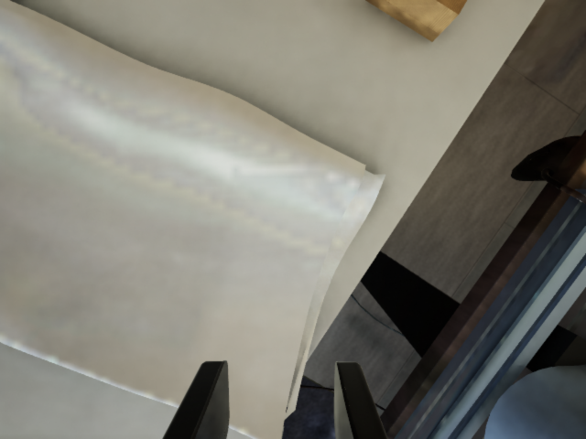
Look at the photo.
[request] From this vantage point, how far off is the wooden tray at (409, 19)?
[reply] About 151mm.
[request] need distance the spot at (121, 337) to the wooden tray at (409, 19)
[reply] About 239mm.
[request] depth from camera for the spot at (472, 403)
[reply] About 279mm.
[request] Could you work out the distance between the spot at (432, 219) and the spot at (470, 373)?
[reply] About 848mm.
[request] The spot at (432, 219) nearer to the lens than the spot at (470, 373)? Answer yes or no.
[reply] No.
